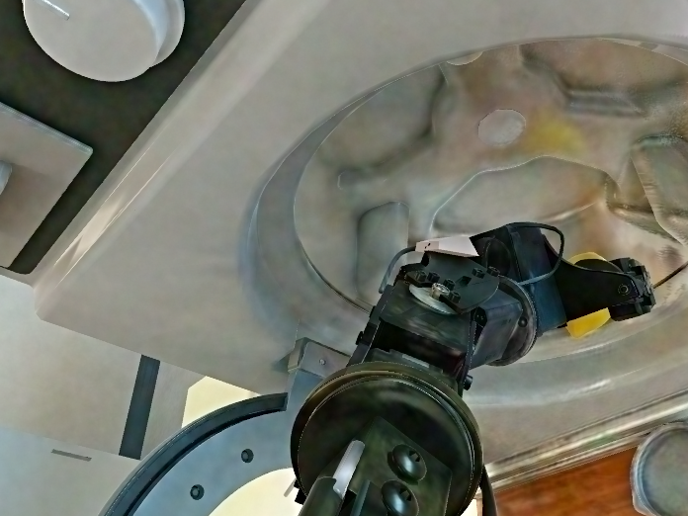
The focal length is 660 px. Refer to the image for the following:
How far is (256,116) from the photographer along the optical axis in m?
0.245

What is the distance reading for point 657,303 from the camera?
386 millimetres

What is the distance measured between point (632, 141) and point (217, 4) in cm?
27.4

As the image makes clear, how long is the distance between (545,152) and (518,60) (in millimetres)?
69

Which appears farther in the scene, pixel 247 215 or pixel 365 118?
pixel 365 118

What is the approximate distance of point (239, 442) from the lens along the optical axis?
0.343 m

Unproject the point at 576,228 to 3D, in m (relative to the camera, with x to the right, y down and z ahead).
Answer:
(0.164, -0.021, 0.458)

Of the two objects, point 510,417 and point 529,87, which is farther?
point 510,417

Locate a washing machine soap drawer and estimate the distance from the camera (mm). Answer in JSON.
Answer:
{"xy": [16, 175], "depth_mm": 288}

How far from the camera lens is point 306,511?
11.7cm

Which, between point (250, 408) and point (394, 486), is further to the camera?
point (250, 408)

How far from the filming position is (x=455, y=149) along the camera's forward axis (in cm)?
40.6

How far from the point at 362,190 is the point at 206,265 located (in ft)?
0.491

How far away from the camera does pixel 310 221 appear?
0.391 meters

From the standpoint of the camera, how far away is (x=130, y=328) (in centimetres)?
36.2

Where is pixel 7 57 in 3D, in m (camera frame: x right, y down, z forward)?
(-0.118, -0.070, 0.248)

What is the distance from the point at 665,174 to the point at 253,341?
9.99 inches

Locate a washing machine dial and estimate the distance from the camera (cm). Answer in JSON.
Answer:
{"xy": [83, 2], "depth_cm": 20.8}

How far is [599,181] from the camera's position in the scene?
17.47 inches
